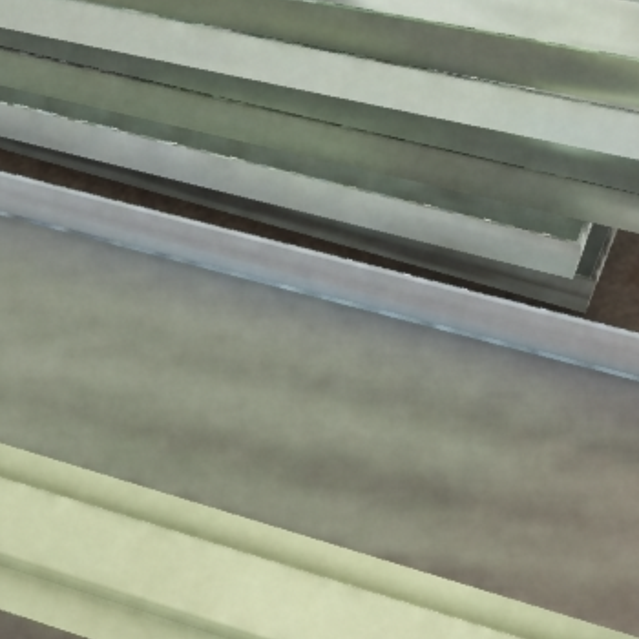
1. What's the camera's distance to point (630, 11)?
A. 28.6 in
B. 50.5 in
C. 16.2 in
A
2. 10 in: is point (345, 492) farther than that from the camera?
A. No
B. Yes
B
3. Give me the depth of point (104, 136).
A. 32.9 in
B. 67.5 in
A
4. Please determine whether point (283, 64) is closer to the camera than point (57, 150).
A. Yes
B. No
A
